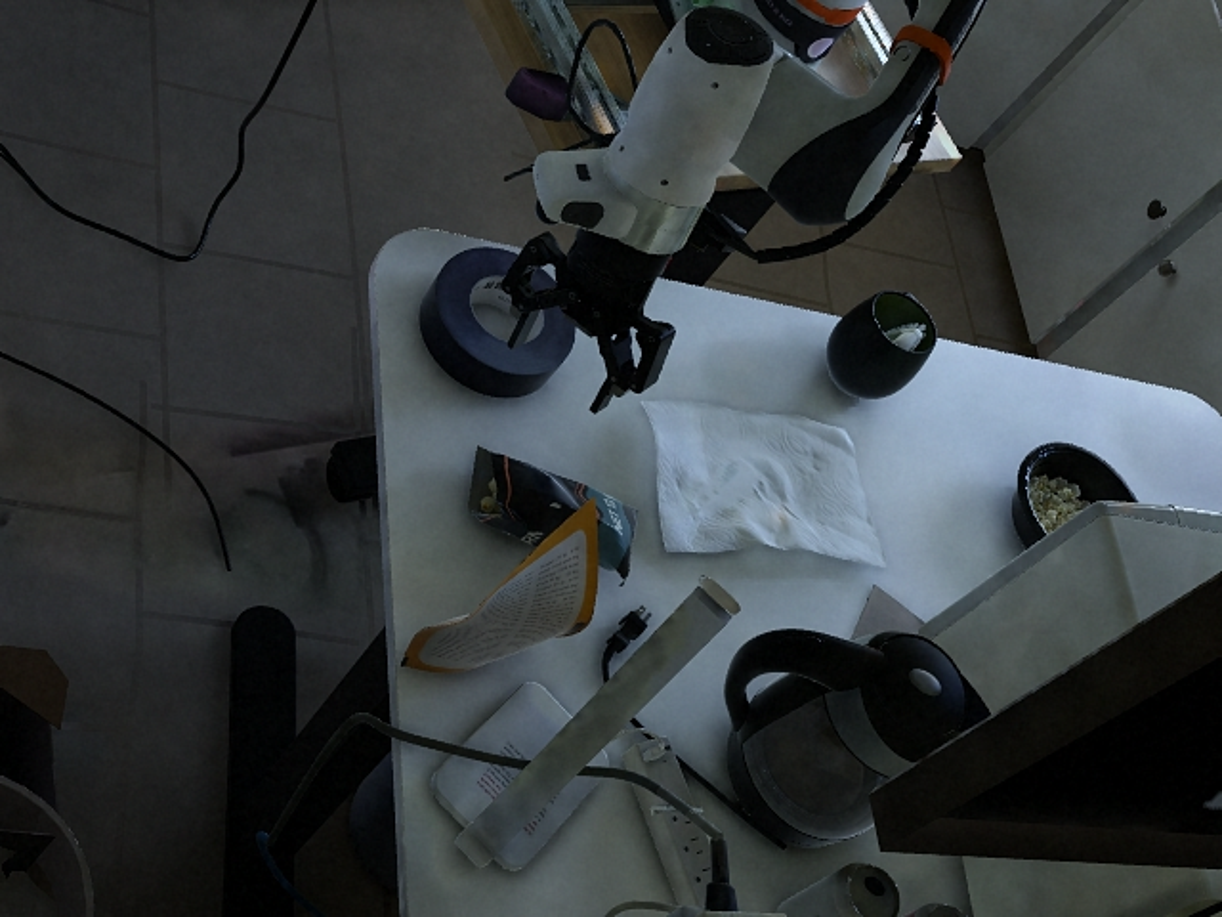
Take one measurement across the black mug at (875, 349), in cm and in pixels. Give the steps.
Real span ≈ 12.9 cm
Edge pixels: (838, 387), (920, 305)
Span in the image = √((920 - 838)² + (387 - 305)²) = 116 px
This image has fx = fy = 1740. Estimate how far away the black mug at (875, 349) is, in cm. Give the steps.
Distance = focal length · real span / span in the image = 1740 · 12.9 / 116 = 193.5 cm
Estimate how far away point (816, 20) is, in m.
1.907
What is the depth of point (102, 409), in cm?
240.8
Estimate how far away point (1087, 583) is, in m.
1.610
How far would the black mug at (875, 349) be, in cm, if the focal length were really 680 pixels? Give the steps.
Distance = focal length · real span / span in the image = 680 · 12.9 / 116 = 75.6 cm
